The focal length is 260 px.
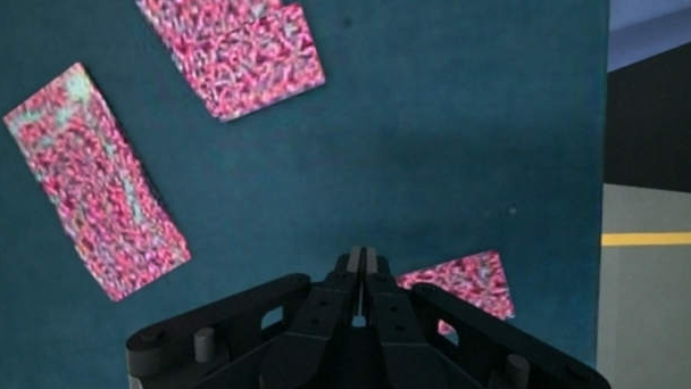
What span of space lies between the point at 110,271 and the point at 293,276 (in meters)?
0.227

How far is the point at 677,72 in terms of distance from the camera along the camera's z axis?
24.0 cm

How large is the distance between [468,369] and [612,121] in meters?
0.403

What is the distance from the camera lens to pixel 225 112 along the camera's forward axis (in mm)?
198

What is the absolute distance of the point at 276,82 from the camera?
0.190 metres

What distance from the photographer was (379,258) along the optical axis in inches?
5.68

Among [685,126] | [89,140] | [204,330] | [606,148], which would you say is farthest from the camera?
[606,148]

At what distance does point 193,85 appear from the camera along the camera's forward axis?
200 mm

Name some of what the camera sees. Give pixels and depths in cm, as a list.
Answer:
- pink speckled rectangle (134, 242): 22.5 cm
- pink card (286, 64): 18.8 cm

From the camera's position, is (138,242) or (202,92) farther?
(138,242)

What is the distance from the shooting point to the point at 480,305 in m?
0.196

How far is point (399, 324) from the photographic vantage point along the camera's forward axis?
0.236 feet

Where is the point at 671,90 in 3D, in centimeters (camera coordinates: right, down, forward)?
(32.4, -10.4, 24.7)

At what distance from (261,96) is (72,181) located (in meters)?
0.181

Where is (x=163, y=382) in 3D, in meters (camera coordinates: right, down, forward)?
(-0.046, 0.048, 0.067)

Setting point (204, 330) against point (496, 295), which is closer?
point (204, 330)

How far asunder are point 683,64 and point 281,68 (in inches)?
14.59

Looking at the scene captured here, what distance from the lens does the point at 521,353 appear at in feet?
0.227
